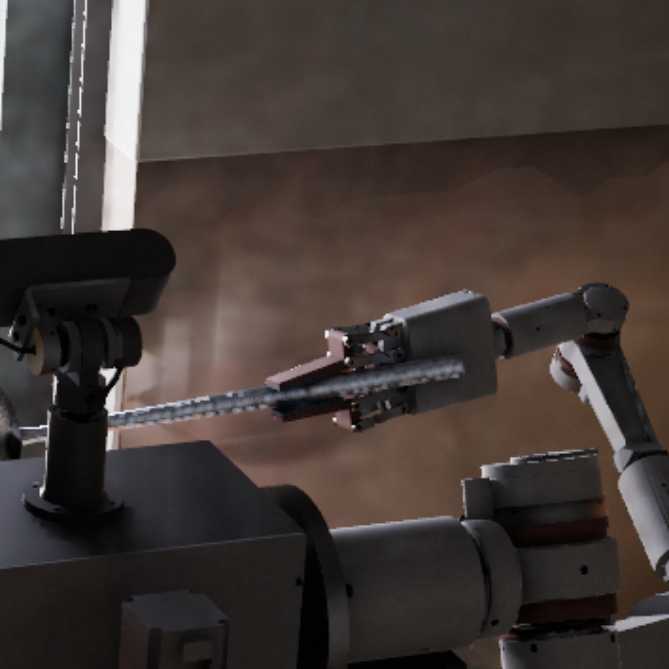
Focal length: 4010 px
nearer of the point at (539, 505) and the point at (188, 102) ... the point at (539, 505)
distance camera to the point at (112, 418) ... 324 cm
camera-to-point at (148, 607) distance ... 253 cm
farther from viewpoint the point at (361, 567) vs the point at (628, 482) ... the point at (628, 482)
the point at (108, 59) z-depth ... 355 cm
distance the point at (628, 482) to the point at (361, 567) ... 61 cm
